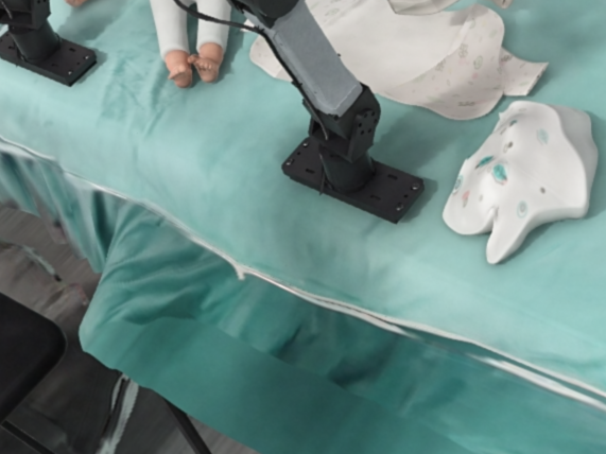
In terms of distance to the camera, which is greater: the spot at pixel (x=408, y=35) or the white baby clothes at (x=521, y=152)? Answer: spot at pixel (x=408, y=35)
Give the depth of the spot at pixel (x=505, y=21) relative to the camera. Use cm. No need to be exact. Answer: 158
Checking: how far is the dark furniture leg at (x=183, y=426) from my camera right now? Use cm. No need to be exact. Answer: 171
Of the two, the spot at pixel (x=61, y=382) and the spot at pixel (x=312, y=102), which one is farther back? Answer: spot at pixel (x=61, y=382)
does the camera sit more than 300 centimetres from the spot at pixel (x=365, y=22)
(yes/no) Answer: No
